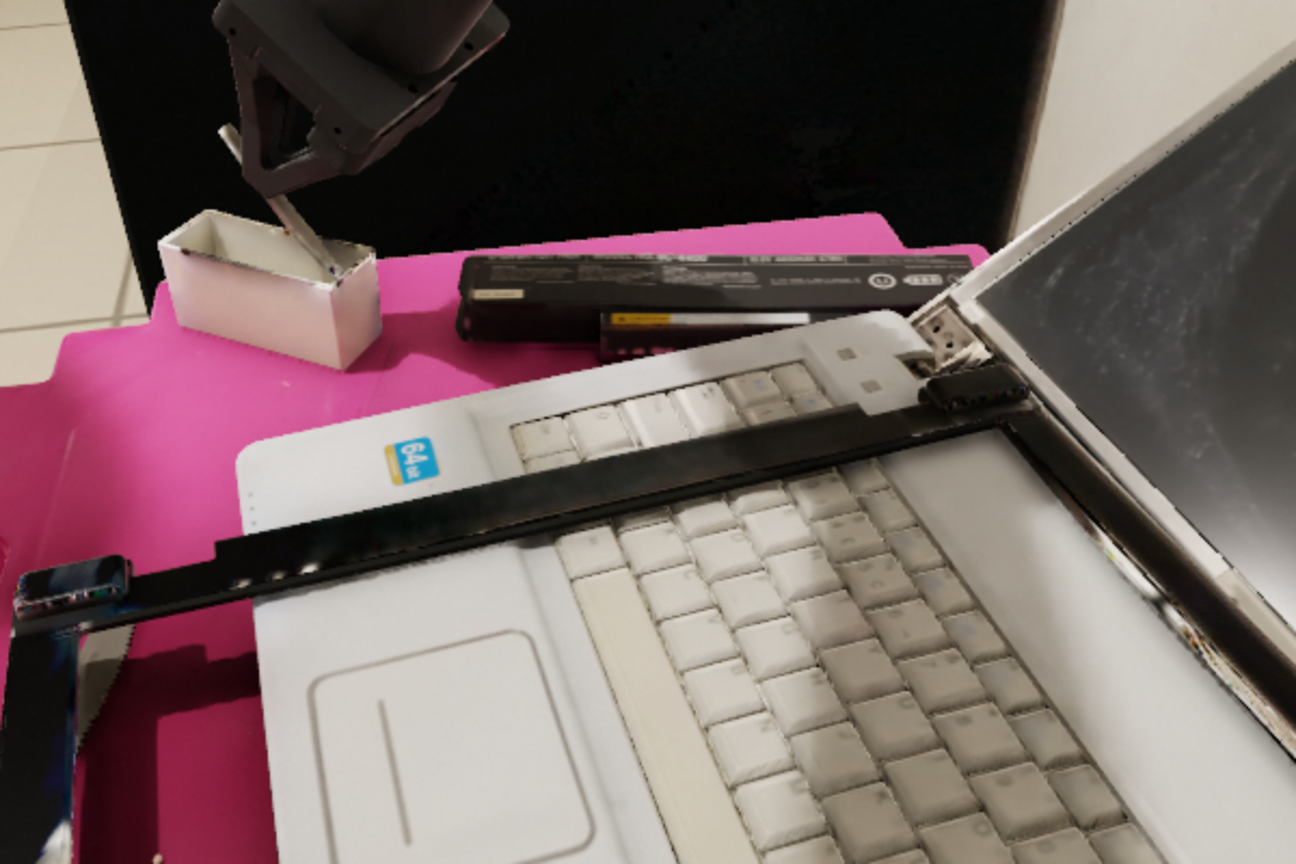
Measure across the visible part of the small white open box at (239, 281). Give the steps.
Real span ~ 9.2 cm
Opposite edges: (164, 264), (379, 314)
Span in the image = sqrt((379 - 164)**2 + (314 - 264)**2) = 221 px
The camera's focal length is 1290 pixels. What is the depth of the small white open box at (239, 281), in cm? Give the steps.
Depth = focal length * real span / span in the image = 1290 * 9.2 / 221 = 53.7 cm
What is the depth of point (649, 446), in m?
0.43
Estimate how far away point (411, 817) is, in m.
0.32
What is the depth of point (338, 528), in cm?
39.5
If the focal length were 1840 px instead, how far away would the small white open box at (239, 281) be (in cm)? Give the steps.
Depth = focal length * real span / span in the image = 1840 * 9.2 / 221 = 76.6 cm
